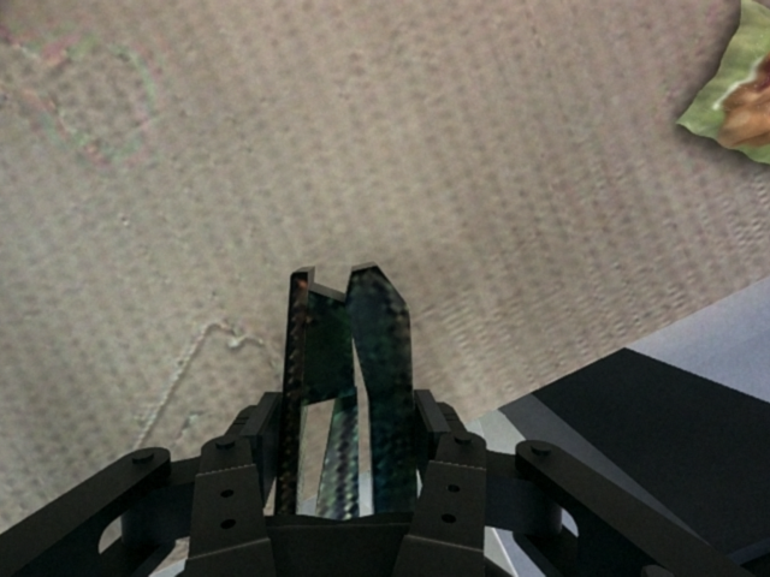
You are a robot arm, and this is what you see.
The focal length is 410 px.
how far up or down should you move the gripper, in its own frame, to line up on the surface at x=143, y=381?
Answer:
The up/down offset of the surface at x=143, y=381 from the tool axis, in the tool frame, is 0.011 m down.
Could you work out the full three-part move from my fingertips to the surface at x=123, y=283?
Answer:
Should be 0.120 m to the left, 0.043 m up and 0.077 m forward.
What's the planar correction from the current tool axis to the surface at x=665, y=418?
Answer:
The in-plane displacement from the gripper axis to the surface at x=665, y=418 amounts to 0.291 m to the right and 0.100 m down.
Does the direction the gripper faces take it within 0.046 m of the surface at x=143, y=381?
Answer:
No
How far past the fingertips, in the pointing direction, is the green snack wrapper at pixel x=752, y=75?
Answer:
The green snack wrapper at pixel x=752, y=75: 0.060 m.
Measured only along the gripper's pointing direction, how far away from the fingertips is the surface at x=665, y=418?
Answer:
Close to 0.213 m.
